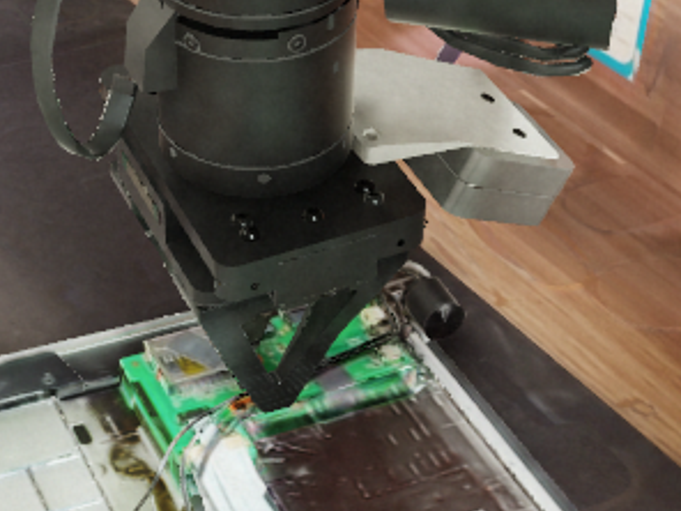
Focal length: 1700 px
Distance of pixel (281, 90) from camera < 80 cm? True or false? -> true
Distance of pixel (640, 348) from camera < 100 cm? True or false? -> true
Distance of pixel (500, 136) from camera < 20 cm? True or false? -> false
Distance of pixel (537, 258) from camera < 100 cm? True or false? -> true
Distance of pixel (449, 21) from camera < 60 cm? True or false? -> true
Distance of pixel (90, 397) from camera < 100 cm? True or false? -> true
